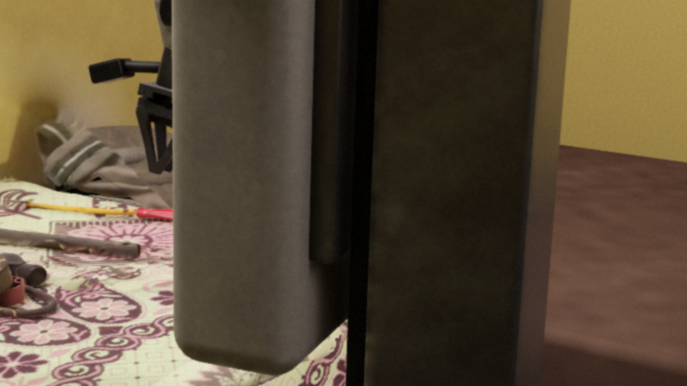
The difference in camera distance, the screwdriver located at (162,215) minus the point at (298,147), is 2 feet.
In this photo, of the point at (321,186) and the dark tube located at (89,246), the more distant one is the dark tube located at (89,246).
The nearer to the camera, of the point at (135,174) and the point at (585,368), is the point at (585,368).
Of the point at (77,28) and the point at (677,140), the one farther from the camera is the point at (677,140).
The z-distance from the camera to the point at (597,171) is 6 feet.
A straight line from the screwdriver located at (162,215) to the point at (597,171) would be 3 feet long.
The estimated distance from the dark tube located at (89,246) to the point at (677,140) is 4 feet.
Straight-line distance, the point at (77,28) to the point at (321,186): 3 feet.
